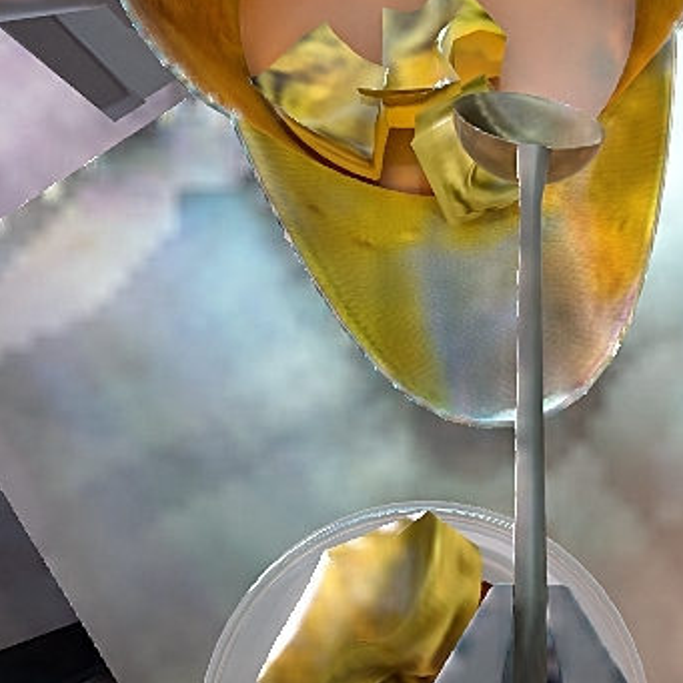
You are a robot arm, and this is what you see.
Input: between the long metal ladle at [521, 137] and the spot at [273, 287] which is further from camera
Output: The spot at [273, 287]
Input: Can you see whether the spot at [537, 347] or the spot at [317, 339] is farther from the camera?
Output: The spot at [317, 339]
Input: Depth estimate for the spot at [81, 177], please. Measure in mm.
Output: ~361 mm
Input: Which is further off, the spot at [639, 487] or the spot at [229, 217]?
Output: The spot at [229, 217]
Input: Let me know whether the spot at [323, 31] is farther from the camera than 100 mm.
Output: Yes
